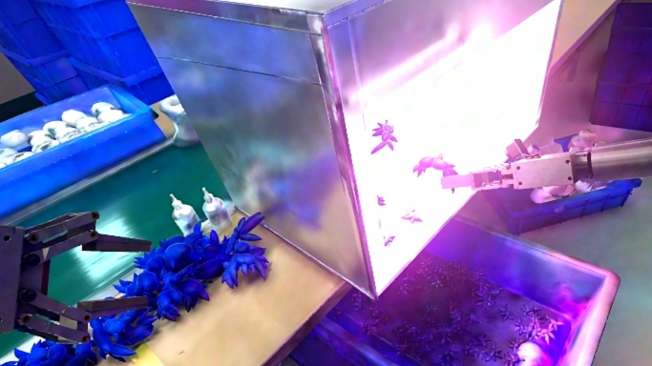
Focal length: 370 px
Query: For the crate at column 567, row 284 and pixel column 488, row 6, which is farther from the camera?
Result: The crate at column 567, row 284.
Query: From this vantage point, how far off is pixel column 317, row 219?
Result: 20.7 inches.
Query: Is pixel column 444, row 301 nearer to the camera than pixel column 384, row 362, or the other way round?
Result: Pixel column 384, row 362.
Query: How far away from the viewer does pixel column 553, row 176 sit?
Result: 18.9 inches.
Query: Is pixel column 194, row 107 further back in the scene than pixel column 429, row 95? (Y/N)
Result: N.
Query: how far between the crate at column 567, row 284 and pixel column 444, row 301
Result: 11.0 inches.
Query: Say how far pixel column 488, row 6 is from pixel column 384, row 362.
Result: 24.1 inches.
